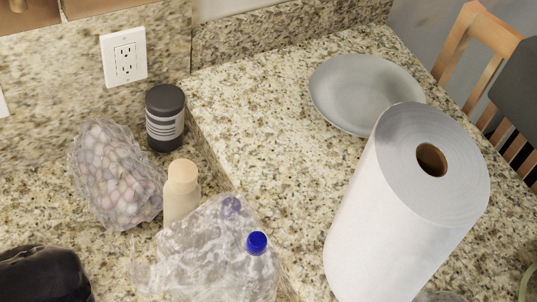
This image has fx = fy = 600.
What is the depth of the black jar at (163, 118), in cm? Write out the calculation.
Physical size ≈ 6.5 cm
Edges: (146, 118), (183, 118)
Size in the image = 183 − 146 = 37 px
Distance from the camera = focal length × physical size ÷ size in the image = 600 × 6.5 ÷ 37 = 105.4 cm
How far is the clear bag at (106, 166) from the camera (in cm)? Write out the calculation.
Physical size ≈ 18.7 cm
Edges: (79, 132), (149, 221)
Size in the image = √((149 − 79)² + (221 − 132)²) = 113 px
Distance from the camera = focal length × physical size ÷ size in the image = 600 × 18.7 ÷ 113 = 99.3 cm
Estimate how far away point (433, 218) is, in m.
0.66
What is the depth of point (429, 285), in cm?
93.3
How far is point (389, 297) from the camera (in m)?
0.80
